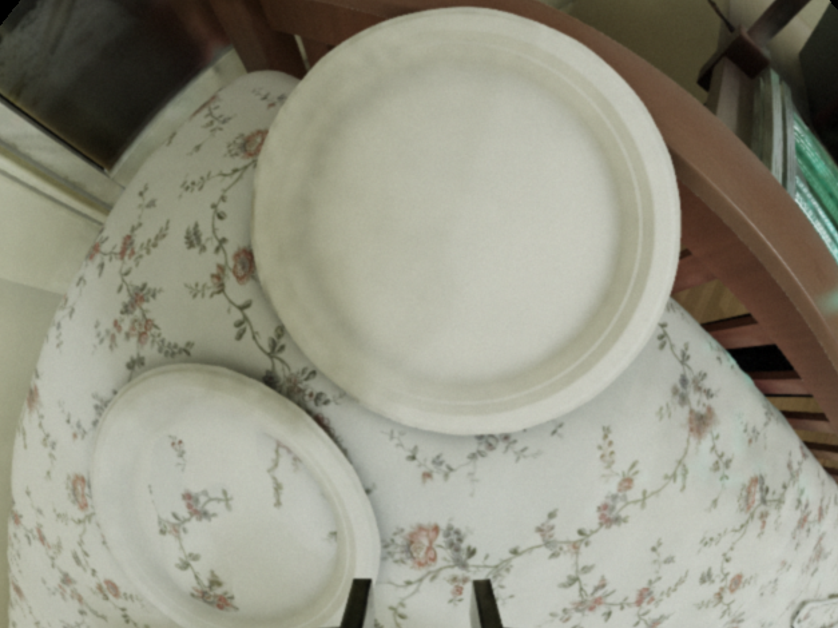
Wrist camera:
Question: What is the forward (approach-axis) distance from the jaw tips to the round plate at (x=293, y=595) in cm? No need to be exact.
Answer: 10

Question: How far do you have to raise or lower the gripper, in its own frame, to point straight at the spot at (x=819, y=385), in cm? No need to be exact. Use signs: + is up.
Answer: 5

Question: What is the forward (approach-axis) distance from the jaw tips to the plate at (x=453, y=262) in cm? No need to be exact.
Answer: 10

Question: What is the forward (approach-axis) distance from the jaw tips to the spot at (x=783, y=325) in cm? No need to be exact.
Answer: 10

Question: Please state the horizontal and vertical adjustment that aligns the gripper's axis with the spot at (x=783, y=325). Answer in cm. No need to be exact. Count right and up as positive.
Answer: [31, 10]

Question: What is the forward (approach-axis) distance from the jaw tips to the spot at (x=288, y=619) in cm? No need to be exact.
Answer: 9

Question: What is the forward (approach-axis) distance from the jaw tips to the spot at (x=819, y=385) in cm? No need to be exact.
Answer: 9

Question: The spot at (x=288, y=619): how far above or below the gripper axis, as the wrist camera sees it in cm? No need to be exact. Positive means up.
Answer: -14

